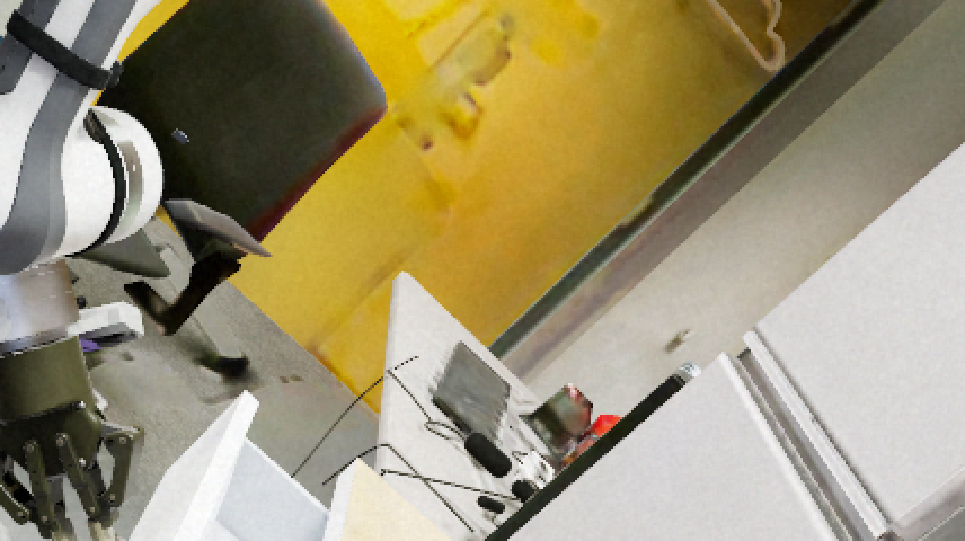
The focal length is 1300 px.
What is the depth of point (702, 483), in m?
1.012
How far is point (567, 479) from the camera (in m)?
1.625
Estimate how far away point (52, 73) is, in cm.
76.6
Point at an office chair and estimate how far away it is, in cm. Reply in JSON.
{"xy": [233, 183], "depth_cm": 260.4}
